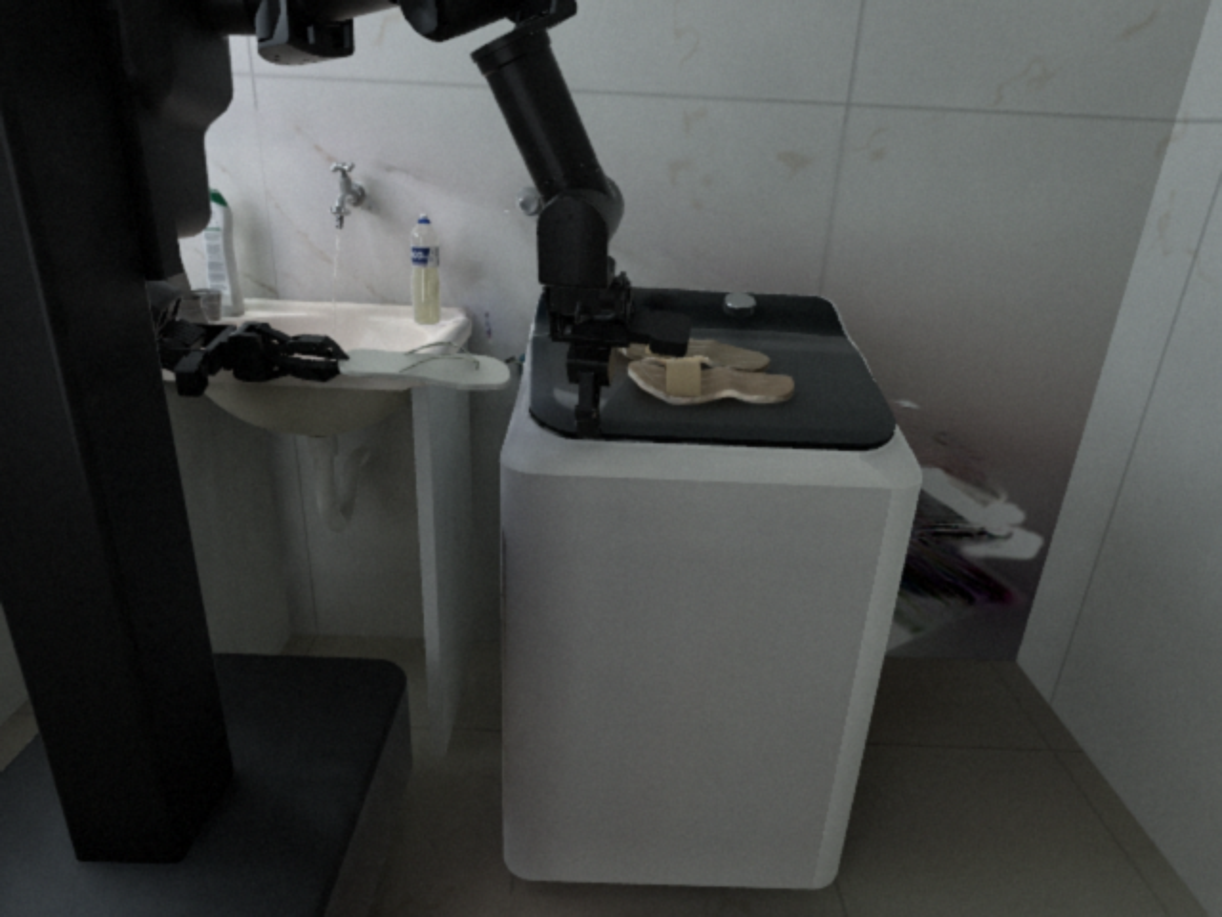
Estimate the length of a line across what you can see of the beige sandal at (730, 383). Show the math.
Real size ≈ 24.4 cm
Opposite edges: (637, 383), (793, 383)
Apparent size = 793 - 637 = 156 px
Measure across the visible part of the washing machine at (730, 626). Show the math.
Real size ≈ 60.8 cm
Opposite edges: (500, 577), (883, 660)
Apparent size = sqrt((883 - 500)^2 + (660 - 577)^2) = 392 px
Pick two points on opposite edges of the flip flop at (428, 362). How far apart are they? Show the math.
Real size ≈ 26.1 cm
Opposite edges: (345, 353), (509, 372)
Apparent size = sqrt((509 - 345)^2 + (372 - 353)^2) = 165 px
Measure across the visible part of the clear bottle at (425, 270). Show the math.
Real size ≈ 20.4 cm
Opposite edges: (425, 223), (425, 324)
Apparent size = 324 - 223 = 101 px
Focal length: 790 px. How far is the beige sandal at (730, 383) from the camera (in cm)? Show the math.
Distance from the camera = focal length * real size / apparent size = 790 * 24.4 / 156 = 123.6 cm
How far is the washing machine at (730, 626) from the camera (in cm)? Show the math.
Distance from the camera = focal length * real size / apparent size = 790 * 60.8 / 392 = 122.5 cm
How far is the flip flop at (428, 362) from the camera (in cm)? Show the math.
Distance from the camera = focal length * real size / apparent size = 790 * 26.1 / 165 = 125.0 cm
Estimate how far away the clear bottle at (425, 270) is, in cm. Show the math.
Distance from the camera = focal length * real size / apparent size = 790 * 20.4 / 101 = 159.6 cm
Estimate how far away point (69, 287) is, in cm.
81.8
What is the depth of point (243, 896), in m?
1.058
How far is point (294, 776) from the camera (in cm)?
125.2
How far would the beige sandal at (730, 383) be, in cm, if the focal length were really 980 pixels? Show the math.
Distance from the camera = focal length * real size / apparent size = 980 * 24.4 / 156 = 153.3 cm
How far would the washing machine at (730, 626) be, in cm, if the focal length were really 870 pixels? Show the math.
Distance from the camera = focal length * real size / apparent size = 870 * 60.8 / 392 = 134.9 cm
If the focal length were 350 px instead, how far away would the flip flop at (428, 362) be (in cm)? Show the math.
Distance from the camera = focal length * real size / apparent size = 350 * 26.1 / 165 = 55.4 cm
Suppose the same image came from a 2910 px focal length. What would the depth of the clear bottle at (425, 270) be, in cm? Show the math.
Distance from the camera = focal length * real size / apparent size = 2910 * 20.4 / 101 = 587.8 cm
